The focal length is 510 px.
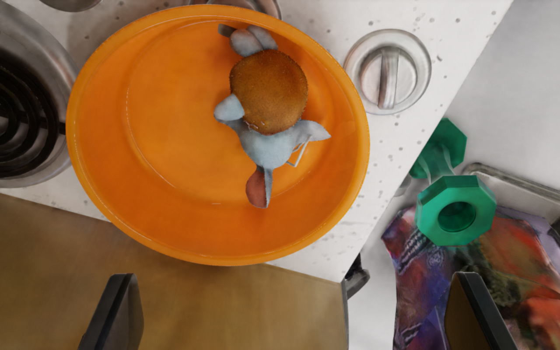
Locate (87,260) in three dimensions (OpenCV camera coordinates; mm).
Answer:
(-132, 59, 352)

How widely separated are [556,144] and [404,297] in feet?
1.37

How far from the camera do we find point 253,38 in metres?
0.26

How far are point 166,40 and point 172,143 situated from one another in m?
0.07

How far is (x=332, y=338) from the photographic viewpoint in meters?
0.37

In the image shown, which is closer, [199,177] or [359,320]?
[199,177]

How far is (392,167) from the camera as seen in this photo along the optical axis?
1.146 feet

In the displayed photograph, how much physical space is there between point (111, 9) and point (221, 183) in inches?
4.79

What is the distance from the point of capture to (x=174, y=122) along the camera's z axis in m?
0.31

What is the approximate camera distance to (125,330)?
0.13 m

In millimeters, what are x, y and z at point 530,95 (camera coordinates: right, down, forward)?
(455, -145, 936)

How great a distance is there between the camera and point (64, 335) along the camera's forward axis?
0.30 meters

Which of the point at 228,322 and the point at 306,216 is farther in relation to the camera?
the point at 228,322

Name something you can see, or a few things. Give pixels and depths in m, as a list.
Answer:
- stove knob [386,82]: 0.291 m
- plush toy [257,102]: 0.252 m

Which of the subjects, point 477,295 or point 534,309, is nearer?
point 477,295

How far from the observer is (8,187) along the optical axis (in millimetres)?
355

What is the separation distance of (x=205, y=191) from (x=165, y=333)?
0.09 m

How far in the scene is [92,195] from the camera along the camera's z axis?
0.29 meters
